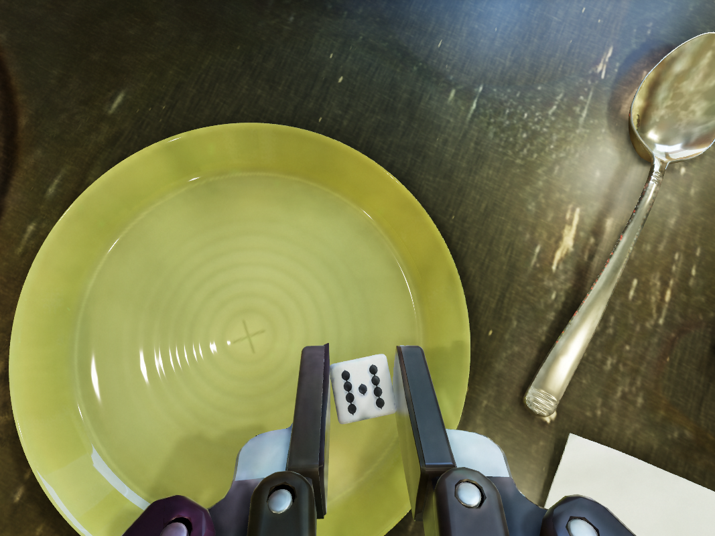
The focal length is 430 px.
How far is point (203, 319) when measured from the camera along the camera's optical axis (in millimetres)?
186

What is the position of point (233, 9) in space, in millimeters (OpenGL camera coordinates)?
(-65, 136, -222)

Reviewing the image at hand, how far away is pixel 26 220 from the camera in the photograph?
0.644ft

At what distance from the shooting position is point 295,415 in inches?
3.84

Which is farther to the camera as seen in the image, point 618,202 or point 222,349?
point 618,202

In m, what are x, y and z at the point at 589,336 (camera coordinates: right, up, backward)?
(0.100, -0.029, -0.190)

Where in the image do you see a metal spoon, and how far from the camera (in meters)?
[703,98], 0.214 meters

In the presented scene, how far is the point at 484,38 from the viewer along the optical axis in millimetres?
225

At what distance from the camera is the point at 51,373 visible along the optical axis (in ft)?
0.568

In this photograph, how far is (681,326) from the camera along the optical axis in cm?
20.1

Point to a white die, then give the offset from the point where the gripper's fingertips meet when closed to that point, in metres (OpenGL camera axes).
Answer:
(367,388), offset (0.001, -0.003, 0.008)

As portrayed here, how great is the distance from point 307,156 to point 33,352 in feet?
0.465

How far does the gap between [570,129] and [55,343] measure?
0.848 feet

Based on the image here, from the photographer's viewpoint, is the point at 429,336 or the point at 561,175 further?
the point at 561,175

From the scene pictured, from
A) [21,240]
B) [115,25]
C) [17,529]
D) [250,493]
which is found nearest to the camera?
[250,493]

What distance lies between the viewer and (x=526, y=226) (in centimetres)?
20.7

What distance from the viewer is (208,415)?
17.9 cm

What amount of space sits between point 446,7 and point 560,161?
10.1 centimetres

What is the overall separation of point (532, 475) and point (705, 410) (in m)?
0.082
